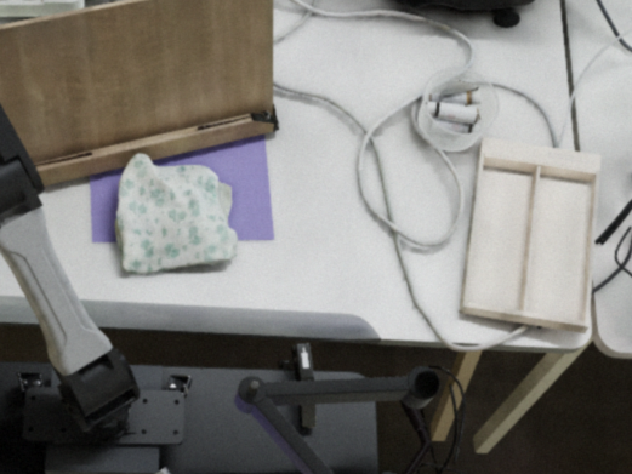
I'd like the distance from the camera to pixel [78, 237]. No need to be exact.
1.6 metres
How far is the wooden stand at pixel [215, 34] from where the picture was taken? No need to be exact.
1.6 metres
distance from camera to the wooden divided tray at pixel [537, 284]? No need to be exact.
1.7 metres
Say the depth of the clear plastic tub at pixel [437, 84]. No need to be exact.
1.8 metres
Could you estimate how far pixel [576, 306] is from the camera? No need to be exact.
1.7 metres
